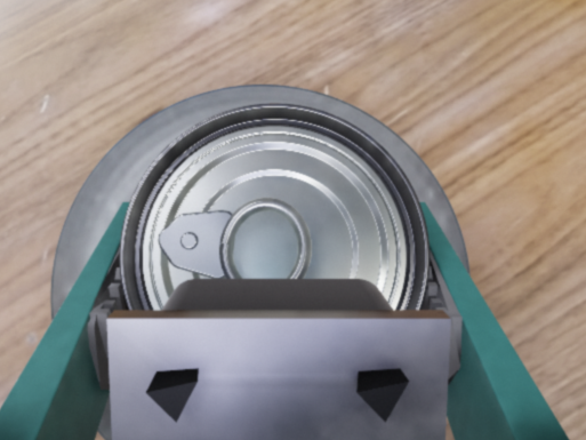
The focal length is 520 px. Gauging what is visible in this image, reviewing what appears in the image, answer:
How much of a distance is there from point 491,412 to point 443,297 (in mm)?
25

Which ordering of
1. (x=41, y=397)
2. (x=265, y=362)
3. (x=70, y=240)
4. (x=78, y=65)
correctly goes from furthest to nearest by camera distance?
(x=78, y=65)
(x=70, y=240)
(x=41, y=397)
(x=265, y=362)

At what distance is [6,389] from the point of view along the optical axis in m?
0.21

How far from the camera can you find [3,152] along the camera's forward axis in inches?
9.00

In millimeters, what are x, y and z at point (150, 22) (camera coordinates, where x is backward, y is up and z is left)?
(-244, 95, 69)

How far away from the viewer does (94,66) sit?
0.782 feet

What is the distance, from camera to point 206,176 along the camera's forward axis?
0.12 m

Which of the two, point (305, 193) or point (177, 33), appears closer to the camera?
point (305, 193)

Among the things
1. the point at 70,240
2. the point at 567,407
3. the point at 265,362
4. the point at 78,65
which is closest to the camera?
the point at 265,362

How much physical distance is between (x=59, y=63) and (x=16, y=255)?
0.09m

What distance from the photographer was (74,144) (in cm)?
23.1

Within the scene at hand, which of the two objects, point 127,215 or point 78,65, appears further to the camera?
point 78,65

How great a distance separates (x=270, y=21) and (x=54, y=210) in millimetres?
134

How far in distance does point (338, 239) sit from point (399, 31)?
165 mm

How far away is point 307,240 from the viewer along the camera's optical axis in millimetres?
114

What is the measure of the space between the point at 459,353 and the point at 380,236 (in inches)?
1.16

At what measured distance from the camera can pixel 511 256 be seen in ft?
0.75

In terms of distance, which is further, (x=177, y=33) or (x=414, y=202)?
(x=177, y=33)

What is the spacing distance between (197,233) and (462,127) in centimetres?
16.5

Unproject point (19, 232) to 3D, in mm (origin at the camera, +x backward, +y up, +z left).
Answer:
(-222, -6, 120)

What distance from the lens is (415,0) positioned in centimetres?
25.1

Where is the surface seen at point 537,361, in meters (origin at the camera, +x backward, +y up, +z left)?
(-0.219, -0.058, -0.101)

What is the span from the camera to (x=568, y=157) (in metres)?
0.24
